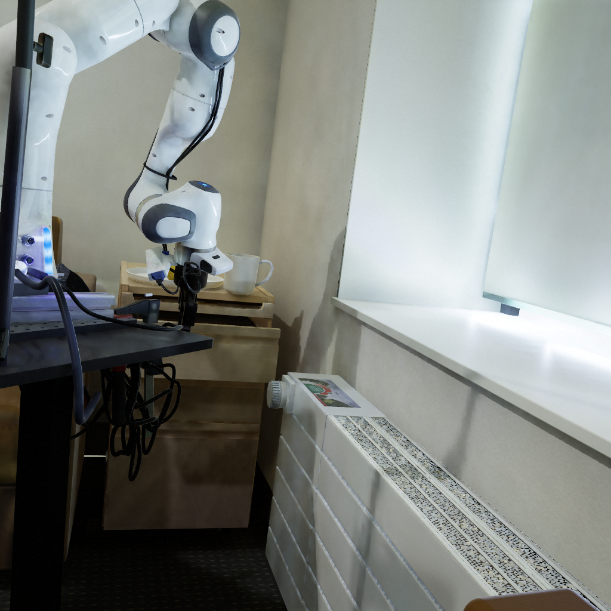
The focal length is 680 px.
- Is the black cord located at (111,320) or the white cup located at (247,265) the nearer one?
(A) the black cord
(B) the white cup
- A
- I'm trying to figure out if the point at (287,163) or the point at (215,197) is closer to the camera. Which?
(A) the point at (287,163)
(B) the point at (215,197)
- B
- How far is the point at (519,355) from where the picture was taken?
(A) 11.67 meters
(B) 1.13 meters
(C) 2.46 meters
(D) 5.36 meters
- B
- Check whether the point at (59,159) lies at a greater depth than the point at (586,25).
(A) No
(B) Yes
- B
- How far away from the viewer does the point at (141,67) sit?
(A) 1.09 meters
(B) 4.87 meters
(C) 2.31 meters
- C
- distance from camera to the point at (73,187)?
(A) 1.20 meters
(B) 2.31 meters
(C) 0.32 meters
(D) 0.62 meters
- B
